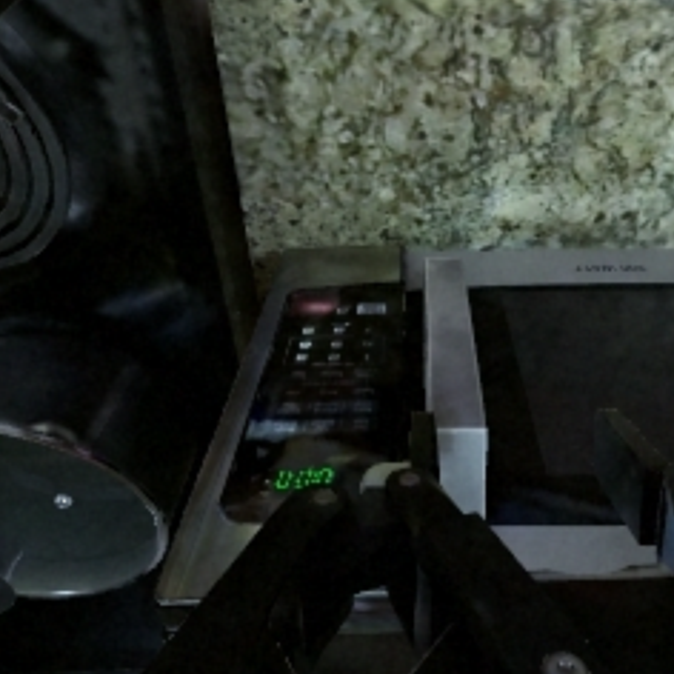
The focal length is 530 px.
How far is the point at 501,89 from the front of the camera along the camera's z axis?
0.345 metres

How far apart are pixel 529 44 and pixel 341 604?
1.154 feet

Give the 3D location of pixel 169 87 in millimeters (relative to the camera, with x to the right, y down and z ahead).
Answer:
(-91, -149, 324)

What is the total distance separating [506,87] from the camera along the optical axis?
343 mm

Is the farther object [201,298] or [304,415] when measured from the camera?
[201,298]

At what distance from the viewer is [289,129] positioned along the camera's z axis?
0.388 meters

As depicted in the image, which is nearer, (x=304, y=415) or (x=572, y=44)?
(x=304, y=415)

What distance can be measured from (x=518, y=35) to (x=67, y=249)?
0.341 metres

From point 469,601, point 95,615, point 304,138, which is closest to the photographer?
point 469,601

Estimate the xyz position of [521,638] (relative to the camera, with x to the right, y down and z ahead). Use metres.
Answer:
(0.026, 0.040, 0.072)

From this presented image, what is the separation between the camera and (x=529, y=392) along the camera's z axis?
0.281 meters

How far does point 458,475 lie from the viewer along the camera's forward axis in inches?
8.85

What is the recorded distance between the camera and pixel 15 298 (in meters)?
0.443

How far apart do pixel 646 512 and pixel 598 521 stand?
0.362 feet

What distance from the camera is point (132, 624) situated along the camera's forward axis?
550 mm

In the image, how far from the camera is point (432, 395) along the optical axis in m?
0.238

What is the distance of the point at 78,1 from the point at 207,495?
10.48 inches
